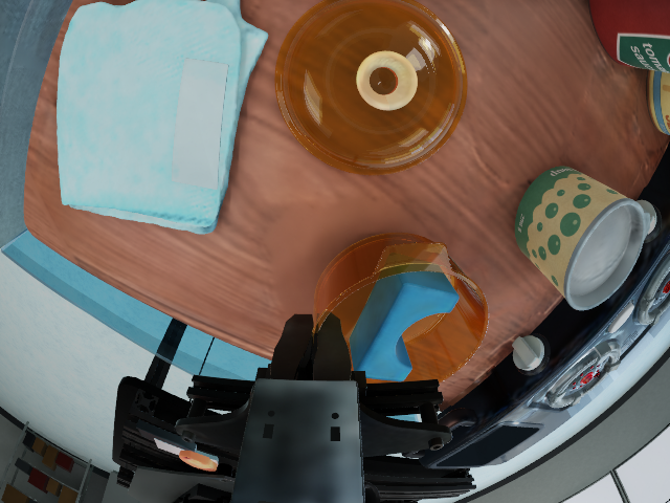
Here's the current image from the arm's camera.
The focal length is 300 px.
pixel <91, 42> compared to pixel <556, 354>, nearer: pixel <91, 42>
larger camera distance the stove knob near <534, 352> or the orange pot lid near <408, 75>: the stove knob
deeper of pixel <363, 430> and the light blue cloth near <172, 113>: the light blue cloth near <172, 113>
more remote of pixel <195, 206> and pixel <257, 64>: pixel <195, 206>
pixel <525, 343> distance from lens: 20 cm
pixel <107, 70> z distance from camera: 10 cm
3D distance between the orange pot lid near <408, 75> and the stove knob near <534, 352>: 22 cm
